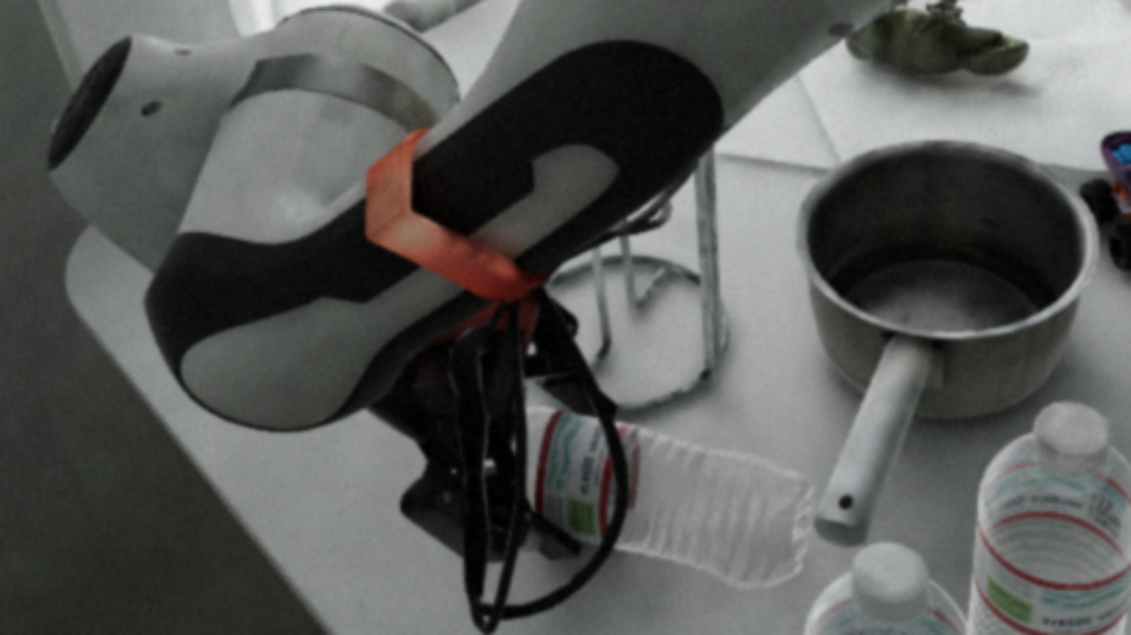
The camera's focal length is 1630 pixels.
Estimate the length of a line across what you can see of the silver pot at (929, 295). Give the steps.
Physical size ≈ 12.6 cm
Edge pixels: (824, 348), (1070, 331)
Size in pixels = √((1070 - 824)² + (348 - 331)²) = 247 px
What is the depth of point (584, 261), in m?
1.027
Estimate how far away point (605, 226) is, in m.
0.533
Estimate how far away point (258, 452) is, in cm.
95.6
